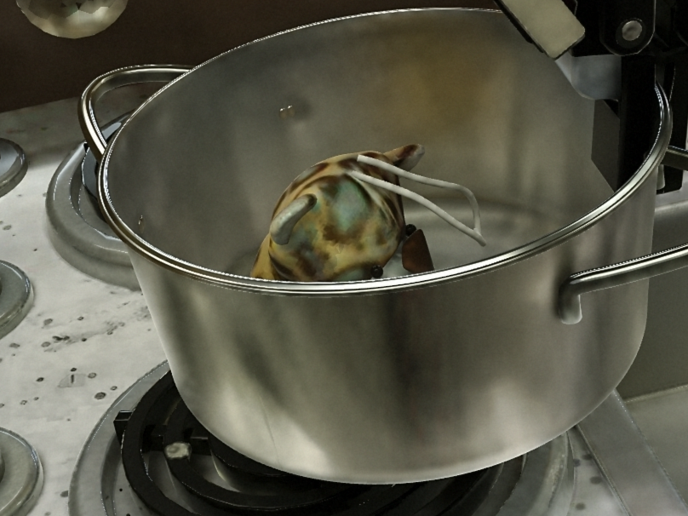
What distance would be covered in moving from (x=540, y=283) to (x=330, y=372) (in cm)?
4.6

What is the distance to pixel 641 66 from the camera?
0.336 metres

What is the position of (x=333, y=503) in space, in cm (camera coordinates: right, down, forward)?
(-0.3, 6.1, 37.5)

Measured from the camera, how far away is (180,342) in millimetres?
329

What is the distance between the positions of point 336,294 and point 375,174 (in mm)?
54

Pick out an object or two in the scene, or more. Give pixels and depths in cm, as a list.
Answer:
- hanging utensil (54, 22): 54.5 cm
- leopard print plush (328, 227): 32.5 cm

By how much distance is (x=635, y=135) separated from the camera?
1.130ft

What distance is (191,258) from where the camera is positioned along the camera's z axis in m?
0.388

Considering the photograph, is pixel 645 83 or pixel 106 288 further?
pixel 106 288

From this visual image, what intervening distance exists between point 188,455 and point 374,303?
12.0 centimetres

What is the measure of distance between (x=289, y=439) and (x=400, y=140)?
0.116 metres

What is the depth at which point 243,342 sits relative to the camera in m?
0.310

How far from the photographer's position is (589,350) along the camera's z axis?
1.056ft

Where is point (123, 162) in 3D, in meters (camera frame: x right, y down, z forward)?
(-0.052, -0.023, 0.356)

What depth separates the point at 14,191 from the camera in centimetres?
56.8

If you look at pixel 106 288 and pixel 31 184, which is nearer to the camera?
pixel 106 288

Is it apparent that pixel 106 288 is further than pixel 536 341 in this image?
Yes

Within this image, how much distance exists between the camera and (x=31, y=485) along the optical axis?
41.5 centimetres
